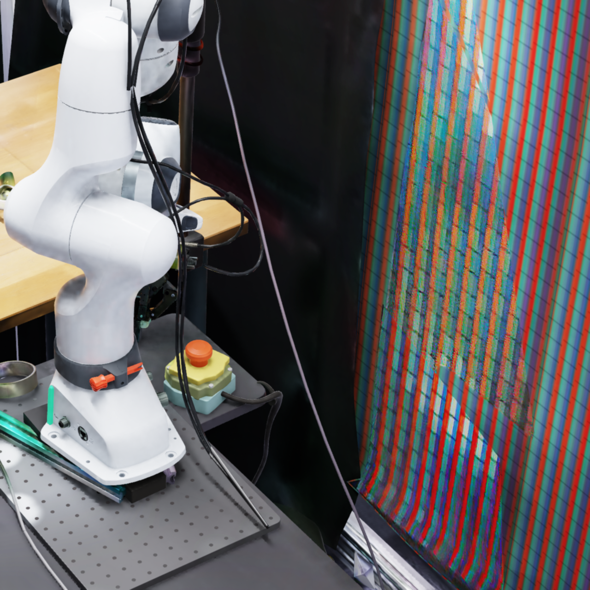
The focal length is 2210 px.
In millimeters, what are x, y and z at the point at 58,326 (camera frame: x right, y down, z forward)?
(-331, 44, 3093)

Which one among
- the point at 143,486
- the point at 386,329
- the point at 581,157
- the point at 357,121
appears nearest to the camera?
the point at 143,486

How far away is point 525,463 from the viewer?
373.1cm

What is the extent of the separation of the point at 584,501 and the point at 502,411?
0.713ft

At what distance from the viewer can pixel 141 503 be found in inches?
123.72

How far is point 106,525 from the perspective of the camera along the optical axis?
310.2 centimetres

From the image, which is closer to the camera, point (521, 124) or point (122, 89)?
point (122, 89)

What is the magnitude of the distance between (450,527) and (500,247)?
2.039 ft

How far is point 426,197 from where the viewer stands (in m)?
3.721

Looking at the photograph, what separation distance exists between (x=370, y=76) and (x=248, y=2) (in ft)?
0.861

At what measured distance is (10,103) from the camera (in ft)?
12.985

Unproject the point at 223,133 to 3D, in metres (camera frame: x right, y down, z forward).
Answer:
(-0.126, -0.284, 3.889)

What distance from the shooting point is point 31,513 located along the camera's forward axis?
3116 mm

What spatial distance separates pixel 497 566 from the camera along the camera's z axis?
3892 mm

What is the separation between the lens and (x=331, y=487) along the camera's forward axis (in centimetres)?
420.0

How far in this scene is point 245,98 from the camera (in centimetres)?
381.4

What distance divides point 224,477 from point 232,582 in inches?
7.95

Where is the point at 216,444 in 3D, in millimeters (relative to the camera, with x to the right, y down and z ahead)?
(-154, 294, 4332)

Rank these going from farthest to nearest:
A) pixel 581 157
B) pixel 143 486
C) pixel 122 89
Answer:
pixel 581 157 → pixel 143 486 → pixel 122 89

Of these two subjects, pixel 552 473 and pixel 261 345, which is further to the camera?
pixel 261 345

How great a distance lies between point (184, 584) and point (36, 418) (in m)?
0.365

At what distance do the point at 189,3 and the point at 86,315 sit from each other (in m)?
0.459

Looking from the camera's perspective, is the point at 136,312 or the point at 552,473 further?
the point at 552,473
